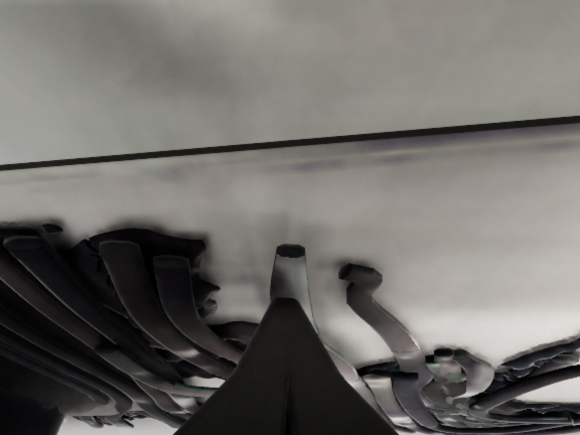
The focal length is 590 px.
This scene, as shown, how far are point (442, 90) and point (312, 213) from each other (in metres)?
0.033

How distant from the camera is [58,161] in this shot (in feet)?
0.277

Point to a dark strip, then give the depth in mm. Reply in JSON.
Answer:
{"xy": [130, 277], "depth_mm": 104}

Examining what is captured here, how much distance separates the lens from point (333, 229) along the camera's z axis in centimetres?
10.0

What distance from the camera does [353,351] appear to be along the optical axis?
0.168 m

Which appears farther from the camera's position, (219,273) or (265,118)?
(219,273)

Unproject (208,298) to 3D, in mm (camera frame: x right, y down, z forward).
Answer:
(-18, 18, 128)

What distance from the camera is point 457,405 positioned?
0.707 feet

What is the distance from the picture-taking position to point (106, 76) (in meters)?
0.068

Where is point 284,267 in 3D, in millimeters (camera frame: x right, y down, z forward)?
(-1, 8, 99)

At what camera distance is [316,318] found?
14.3cm

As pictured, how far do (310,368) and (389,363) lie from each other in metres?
0.095

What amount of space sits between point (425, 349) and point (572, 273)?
59 millimetres

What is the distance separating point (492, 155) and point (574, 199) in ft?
0.063

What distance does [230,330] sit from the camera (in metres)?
0.146

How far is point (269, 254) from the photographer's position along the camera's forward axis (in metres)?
0.110

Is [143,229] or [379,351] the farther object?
[379,351]

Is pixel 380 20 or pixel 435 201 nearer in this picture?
pixel 380 20
